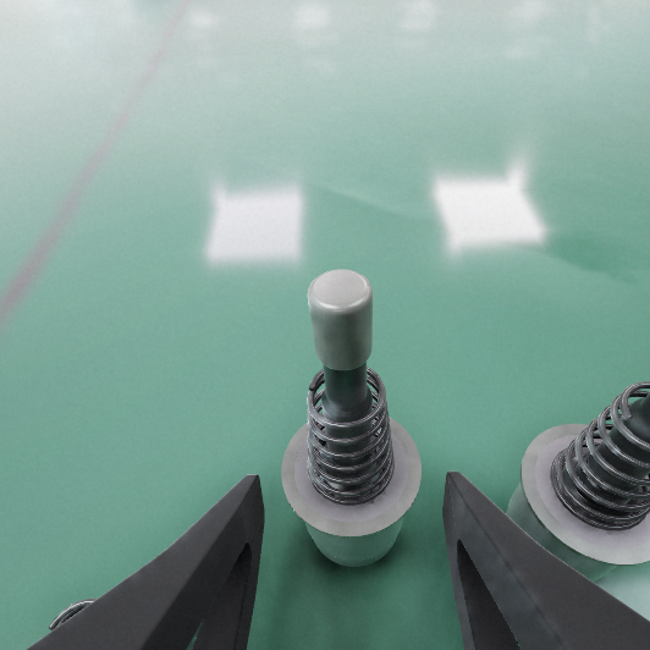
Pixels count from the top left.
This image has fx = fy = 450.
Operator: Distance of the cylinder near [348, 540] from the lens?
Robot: 9.4 cm.
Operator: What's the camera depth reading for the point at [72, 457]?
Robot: 14.1 cm.
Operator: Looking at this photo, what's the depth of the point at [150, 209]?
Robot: 24.1 cm.
